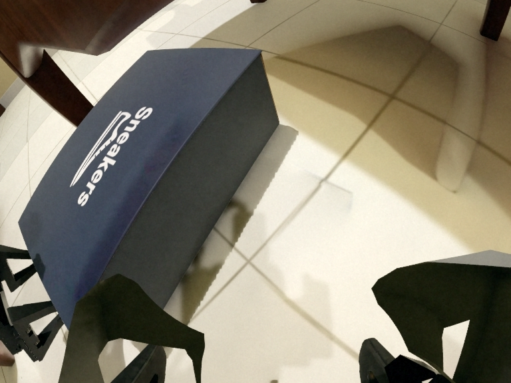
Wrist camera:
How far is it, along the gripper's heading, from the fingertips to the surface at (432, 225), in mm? 127
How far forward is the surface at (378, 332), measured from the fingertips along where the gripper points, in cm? 6.3
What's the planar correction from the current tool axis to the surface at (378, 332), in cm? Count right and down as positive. [10.9, 8.8]
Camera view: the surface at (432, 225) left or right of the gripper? right
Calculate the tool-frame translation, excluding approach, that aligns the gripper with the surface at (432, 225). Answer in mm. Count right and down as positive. [180, 14]
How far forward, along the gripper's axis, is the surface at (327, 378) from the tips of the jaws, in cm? 3.9
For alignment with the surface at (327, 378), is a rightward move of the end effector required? Yes.
